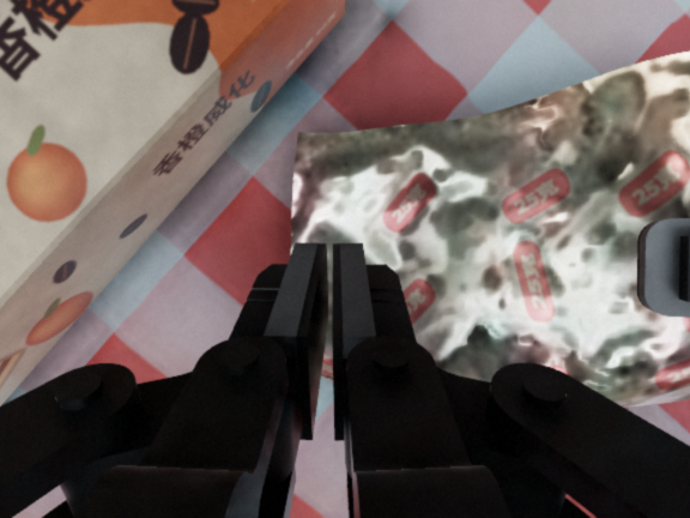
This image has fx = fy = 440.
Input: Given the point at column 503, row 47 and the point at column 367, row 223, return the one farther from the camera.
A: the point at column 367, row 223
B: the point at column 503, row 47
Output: B
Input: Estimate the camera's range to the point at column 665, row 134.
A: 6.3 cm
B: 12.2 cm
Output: B
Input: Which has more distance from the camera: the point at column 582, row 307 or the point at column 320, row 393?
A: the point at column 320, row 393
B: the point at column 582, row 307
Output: A
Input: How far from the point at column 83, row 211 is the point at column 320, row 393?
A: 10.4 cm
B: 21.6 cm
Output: A
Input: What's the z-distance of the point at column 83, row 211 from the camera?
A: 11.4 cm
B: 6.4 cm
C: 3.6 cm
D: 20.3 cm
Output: A
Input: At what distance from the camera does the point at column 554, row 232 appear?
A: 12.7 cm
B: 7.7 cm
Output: A
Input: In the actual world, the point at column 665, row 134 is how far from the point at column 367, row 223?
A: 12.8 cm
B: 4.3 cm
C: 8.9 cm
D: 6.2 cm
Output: C
